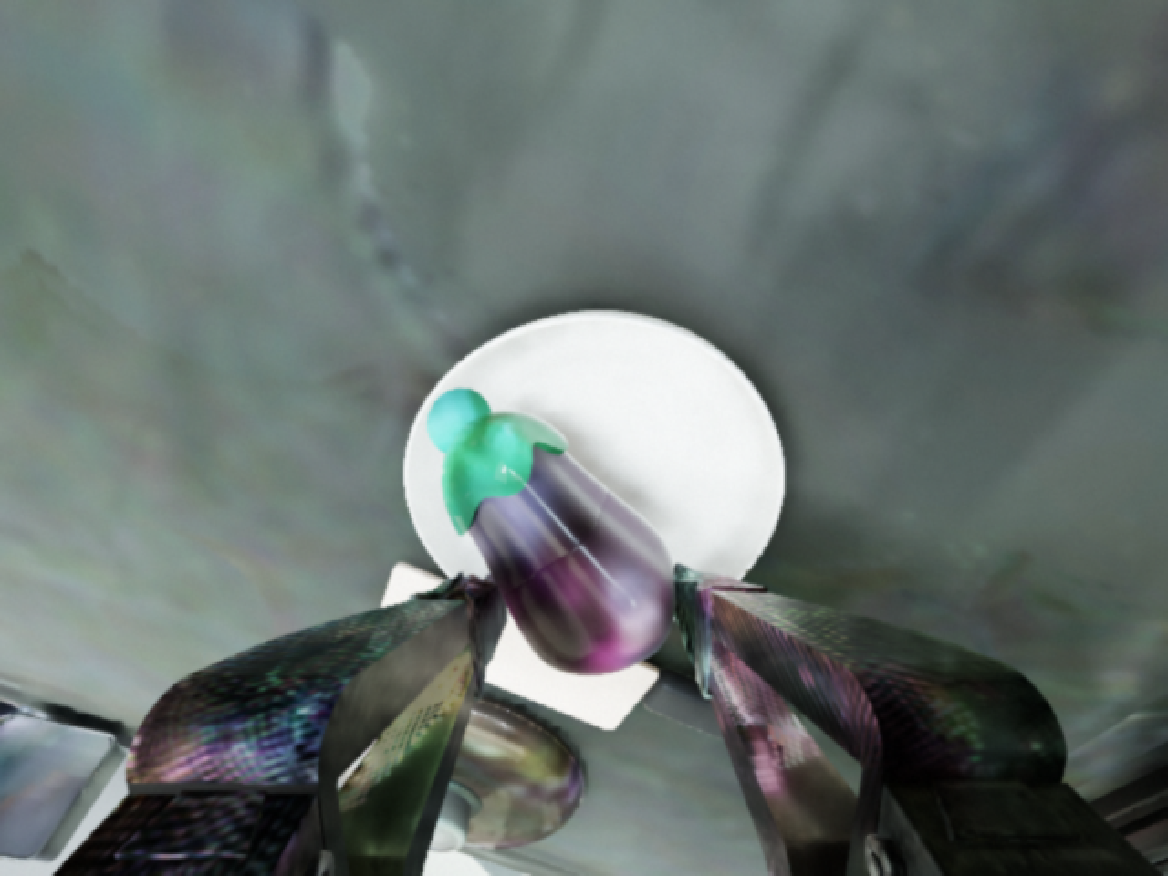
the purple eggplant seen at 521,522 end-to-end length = 7.2 centimeters
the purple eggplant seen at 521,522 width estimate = 3.2 centimeters
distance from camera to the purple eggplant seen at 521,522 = 10.7 centimeters
